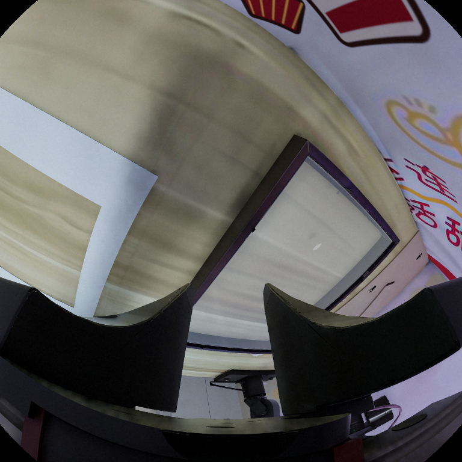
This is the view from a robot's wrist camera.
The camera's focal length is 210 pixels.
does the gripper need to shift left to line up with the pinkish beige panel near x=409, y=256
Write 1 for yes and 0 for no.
0
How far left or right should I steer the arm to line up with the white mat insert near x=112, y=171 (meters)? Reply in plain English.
Maybe 0.094 metres to the left.
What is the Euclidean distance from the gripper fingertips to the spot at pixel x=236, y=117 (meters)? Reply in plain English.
About 0.119 metres.
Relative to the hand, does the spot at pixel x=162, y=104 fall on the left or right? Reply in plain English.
Left, I think.
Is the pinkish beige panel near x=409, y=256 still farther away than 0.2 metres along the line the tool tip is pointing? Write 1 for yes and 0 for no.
0
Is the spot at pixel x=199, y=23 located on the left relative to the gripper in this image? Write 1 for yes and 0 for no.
1
